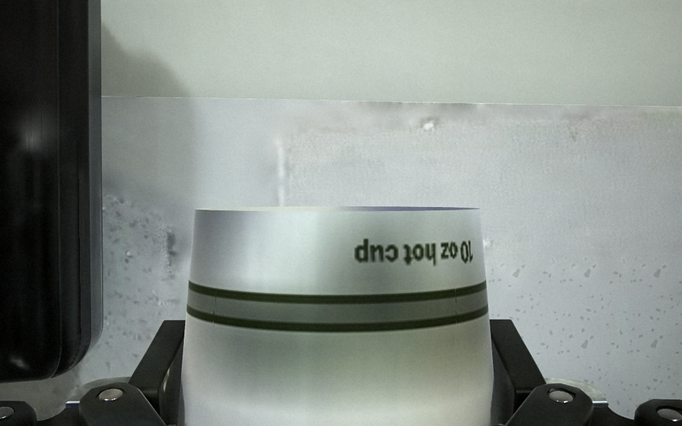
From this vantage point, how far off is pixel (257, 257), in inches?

5.6 inches, roughly.

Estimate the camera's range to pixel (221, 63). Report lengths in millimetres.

I'd say 788 millimetres.

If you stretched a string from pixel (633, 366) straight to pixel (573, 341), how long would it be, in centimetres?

Estimated: 7.6 centimetres.

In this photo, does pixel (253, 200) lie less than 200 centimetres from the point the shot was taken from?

Yes.

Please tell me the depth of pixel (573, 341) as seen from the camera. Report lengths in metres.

Estimated at 0.832 metres.

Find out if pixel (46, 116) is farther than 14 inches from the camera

Yes.

